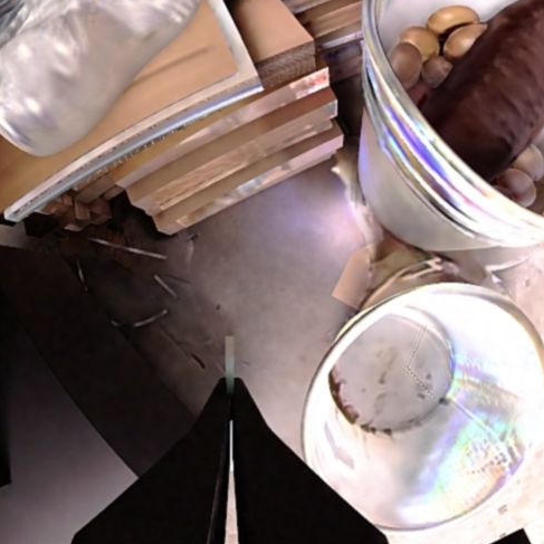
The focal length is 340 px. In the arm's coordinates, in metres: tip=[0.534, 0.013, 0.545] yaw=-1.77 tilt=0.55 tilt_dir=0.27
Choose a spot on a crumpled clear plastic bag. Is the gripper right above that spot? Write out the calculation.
Crumpled clear plastic bag: pixel (28, 45)
Going straight down, the gripper lands at: (307, 309)
Offset right in the picture ≈ -0.176 m
Offset up in the picture ≈ 0.227 m
Picture right, in the arm's axes = (cos(yaw), sin(yaw)) = (cos(-1.77), sin(-1.77)) = (-0.198, -0.980)
Picture up, in the arm's axes = (-sin(yaw), cos(yaw)) = (0.980, -0.198)
Move = offset right × picture right + offset up × picture up = -0.176 × (-0.198, -0.980) + 0.227 × (0.980, -0.198) = (0.257, 0.128) m
Target = tip + move = (0.534, 0.013) + (0.257, 0.128) = (0.791, 0.141) m
Distance to move = √(0.257² + 0.128²) = 0.287 m
Lined up (within 0.02 m)? 0.287 ≥ 0.02, so no
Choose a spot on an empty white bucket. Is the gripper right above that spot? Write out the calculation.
Empty white bucket: pixel (476, 414)
Going straight down, the gripper lands at: (307, 309)
Offset right in the picture ≈ 0.253 m
Offset up in the picture ≈ -0.150 m
Picture right, in the arm's axes = (cos(yaw), sin(yaw)) = (cos(-1.77), sin(-1.77)) = (-0.198, -0.980)
Picture up, in the arm's axes = (-sin(yaw), cos(yaw)) = (0.980, -0.198)
Move = offset right × picture right + offset up × picture up = 0.253 × (-0.198, -0.980) + (-0.150) × (0.980, -0.198) = (-0.197, -0.218) m
Target = tip + move = (0.534, 0.013) + (-0.197, -0.218) = (0.337, -0.205) m
Distance to move = √((-0.197)² + (-0.218)²) = 0.294 m
Lined up (within 0.02 m)? 0.294 ≥ 0.02, so no
